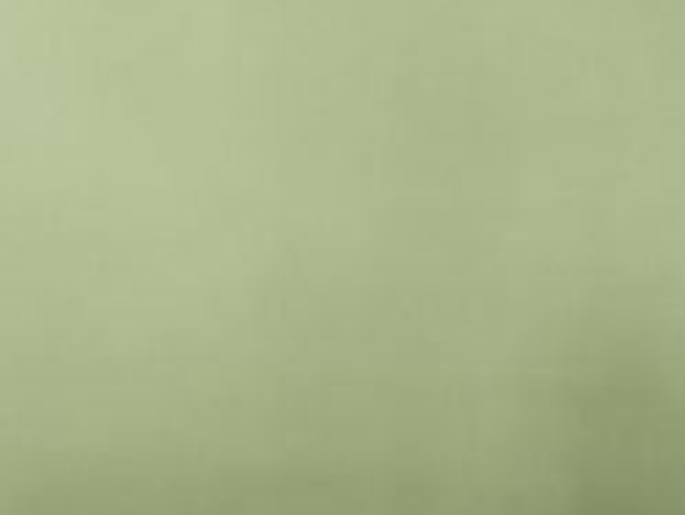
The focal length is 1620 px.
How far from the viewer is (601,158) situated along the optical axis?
0.327 feet

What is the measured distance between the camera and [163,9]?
0.094 metres

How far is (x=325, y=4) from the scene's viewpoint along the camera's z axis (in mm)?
94

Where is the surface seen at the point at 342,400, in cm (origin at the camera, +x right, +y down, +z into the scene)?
(0.0, 1.0, 11.0)

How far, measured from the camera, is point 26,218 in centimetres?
10.2

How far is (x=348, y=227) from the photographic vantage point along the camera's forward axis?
4.03 inches

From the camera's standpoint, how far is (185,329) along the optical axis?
107mm

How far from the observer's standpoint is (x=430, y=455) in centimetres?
11.3

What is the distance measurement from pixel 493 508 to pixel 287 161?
32mm

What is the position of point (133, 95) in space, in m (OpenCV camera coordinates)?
(-0.012, -0.010, 0.097)

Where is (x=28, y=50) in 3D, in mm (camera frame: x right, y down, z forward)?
(-18, -12, 95)

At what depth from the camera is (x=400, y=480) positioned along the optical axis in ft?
0.374

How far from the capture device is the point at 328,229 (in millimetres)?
102
